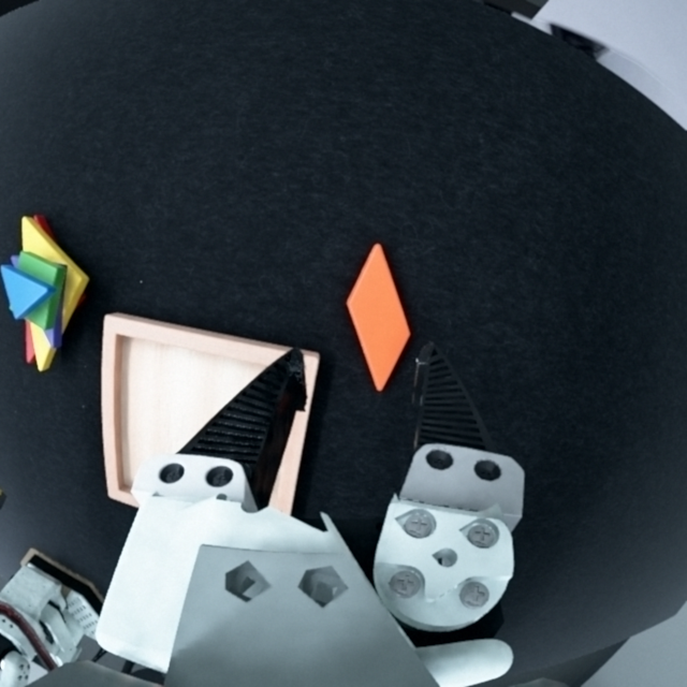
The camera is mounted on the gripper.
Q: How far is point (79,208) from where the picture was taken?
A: 16.5 centimetres
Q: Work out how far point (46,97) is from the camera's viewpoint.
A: 14.6 centimetres
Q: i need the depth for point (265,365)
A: 17.4 centimetres
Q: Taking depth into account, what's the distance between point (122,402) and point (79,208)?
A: 12.2 centimetres
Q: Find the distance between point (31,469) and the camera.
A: 19.4 centimetres
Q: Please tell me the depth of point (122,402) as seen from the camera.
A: 18.3 centimetres
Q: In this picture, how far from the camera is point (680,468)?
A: 22.2 centimetres
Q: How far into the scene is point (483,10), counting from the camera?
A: 15.0 centimetres
